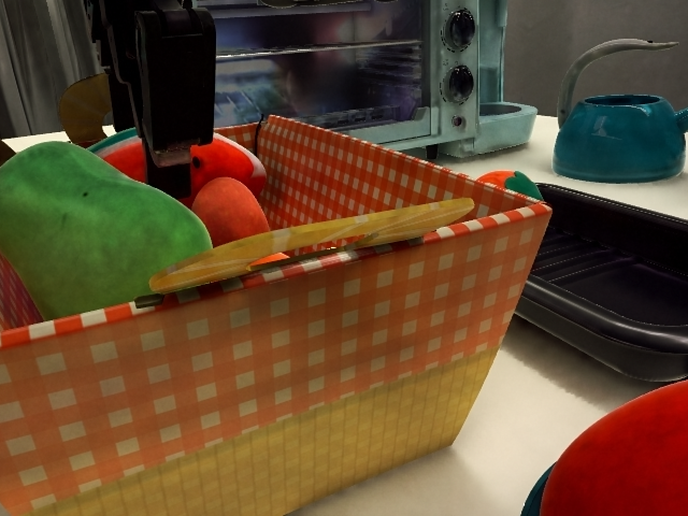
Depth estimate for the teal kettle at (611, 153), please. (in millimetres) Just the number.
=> 556
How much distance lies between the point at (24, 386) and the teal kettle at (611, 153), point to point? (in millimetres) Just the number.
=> 549
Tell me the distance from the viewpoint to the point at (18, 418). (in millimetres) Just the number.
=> 134
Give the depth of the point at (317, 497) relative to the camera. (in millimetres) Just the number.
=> 208
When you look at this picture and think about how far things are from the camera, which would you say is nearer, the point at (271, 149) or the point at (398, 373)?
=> point at (398, 373)
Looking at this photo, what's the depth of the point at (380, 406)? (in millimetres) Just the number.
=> 197
